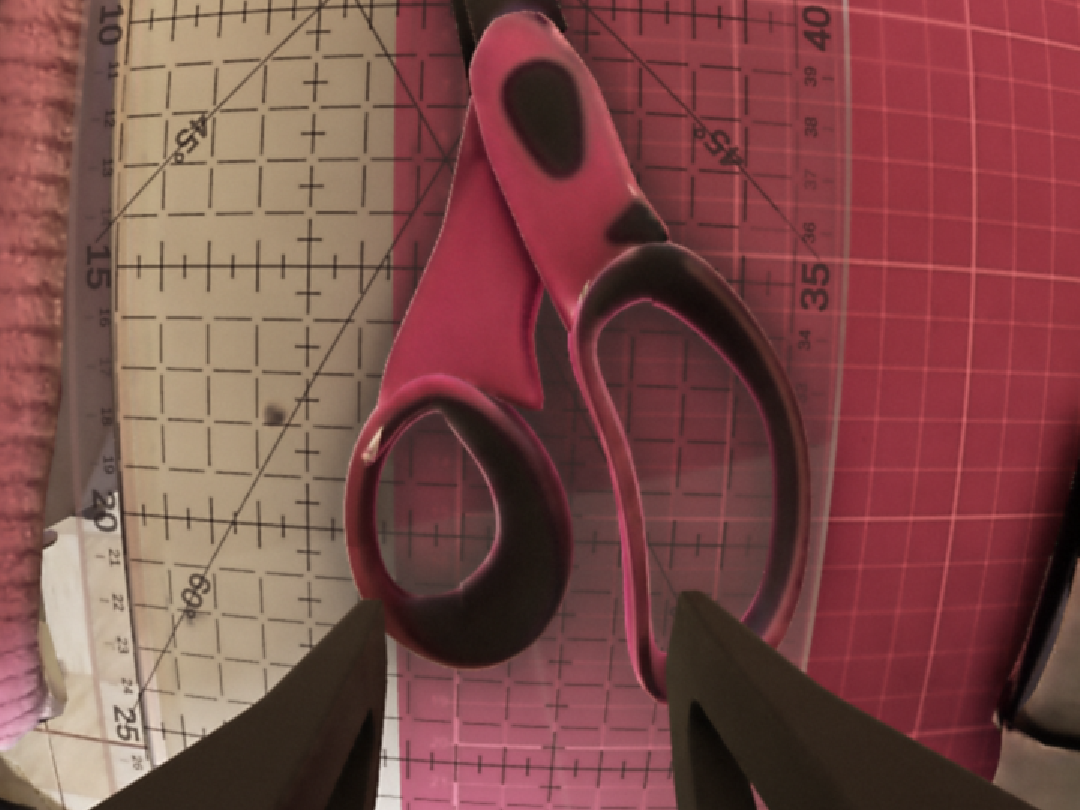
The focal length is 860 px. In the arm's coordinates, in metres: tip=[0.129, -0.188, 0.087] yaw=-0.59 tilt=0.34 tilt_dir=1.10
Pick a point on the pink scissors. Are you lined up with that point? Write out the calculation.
Pink scissors: pixel (539, 165)
Where the gripper would land: (529, 565)
Offset right in the image ≈ 0.001 m
Offset up in the image ≈ 0.065 m
Image right, in the arm's axes = (cos(yaw), sin(yaw)) = (cos(-0.59), sin(-0.59)) = (0.831, -0.556)
Image up, in the arm's axes = (-sin(yaw), cos(yaw)) = (0.556, 0.831)
Move = offset right × image right + offset up × image up = 0.001 × (0.831, -0.556) + 0.065 × (0.556, 0.831) = (0.037, 0.053) m
Goal = tip + move = (0.129, -0.188) + (0.037, 0.053) = (0.166, -0.135) m
Distance to move = √(0.037² + 0.053²) = 0.065 m
Lined up (within 0.02 m)? 0.065 ≥ 0.02, so no
